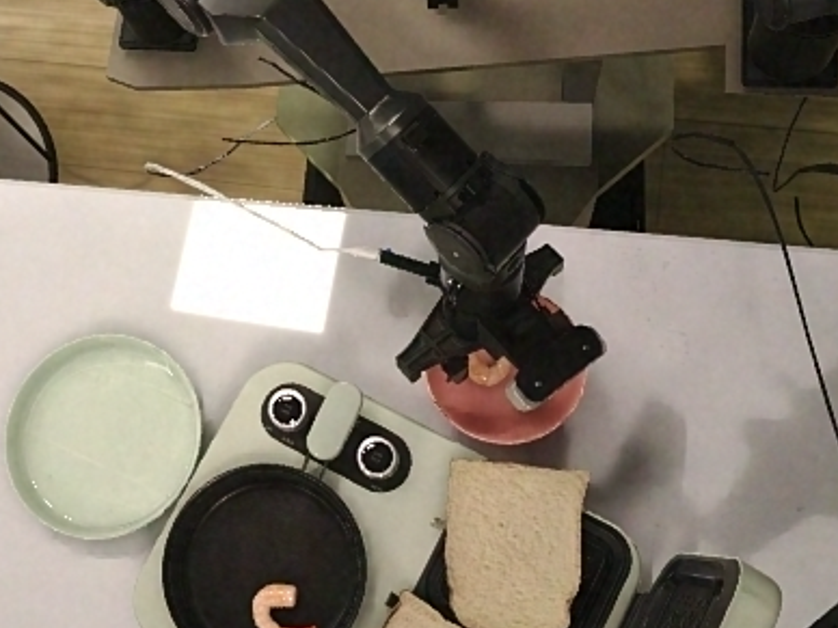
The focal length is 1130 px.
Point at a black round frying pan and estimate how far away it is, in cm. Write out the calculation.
Pixel: (217, 551)
Opposite edges: (168, 534), (360, 529)
Apparent size = √((360 - 168)² + (534 - 529)²) = 192 px
Actual size ≈ 15.4 cm
Depth = focal length · actual size / apparent size = 1130 · 15.4 / 192 = 90.6 cm
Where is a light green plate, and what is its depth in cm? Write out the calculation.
Pixel: (130, 441)
Opposite edges: (102, 334), (102, 539)
Apparent size = 539 - 334 = 205 px
Actual size ≈ 18.2 cm
Depth = focal length · actual size / apparent size = 1130 · 18.2 / 205 = 100.3 cm
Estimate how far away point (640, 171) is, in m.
1.681
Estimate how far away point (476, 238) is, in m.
0.730
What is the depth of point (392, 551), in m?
0.898
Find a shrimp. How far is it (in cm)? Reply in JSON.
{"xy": [262, 616], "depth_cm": 89.6}
